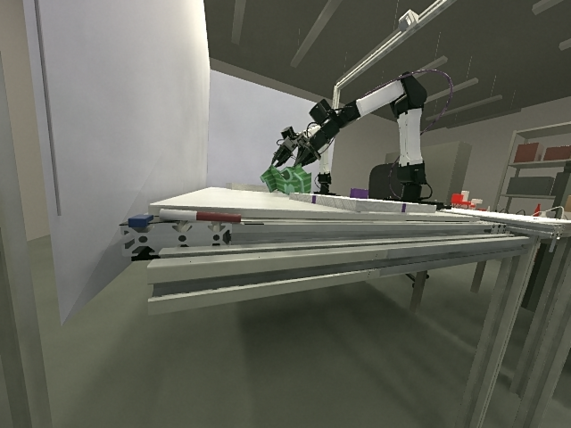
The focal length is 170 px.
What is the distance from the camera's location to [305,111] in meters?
1.43

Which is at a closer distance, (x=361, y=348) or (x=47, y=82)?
(x=47, y=82)

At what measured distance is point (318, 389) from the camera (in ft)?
2.23

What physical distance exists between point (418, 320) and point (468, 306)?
600mm

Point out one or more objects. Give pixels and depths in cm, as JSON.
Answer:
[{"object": "pen", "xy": [195, 215], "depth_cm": 16.1}, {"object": "lid", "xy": [360, 204], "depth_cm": 29.4}]

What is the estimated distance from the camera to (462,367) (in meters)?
0.82

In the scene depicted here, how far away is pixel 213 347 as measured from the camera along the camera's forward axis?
81.7cm

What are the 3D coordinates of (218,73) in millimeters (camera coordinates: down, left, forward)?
(-971, 465, 1159)

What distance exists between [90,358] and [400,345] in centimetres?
148.3

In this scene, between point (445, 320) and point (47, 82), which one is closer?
point (47, 82)

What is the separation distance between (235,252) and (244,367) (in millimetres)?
861

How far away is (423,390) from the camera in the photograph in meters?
0.71

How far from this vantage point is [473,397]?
502mm

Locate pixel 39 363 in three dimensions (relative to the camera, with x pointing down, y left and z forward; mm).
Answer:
(90, 147, 100)

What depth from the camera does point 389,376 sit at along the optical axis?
752 mm

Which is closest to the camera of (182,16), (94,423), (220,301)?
(220,301)

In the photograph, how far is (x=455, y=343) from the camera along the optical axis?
3.156 ft

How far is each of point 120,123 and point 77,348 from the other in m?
1.20
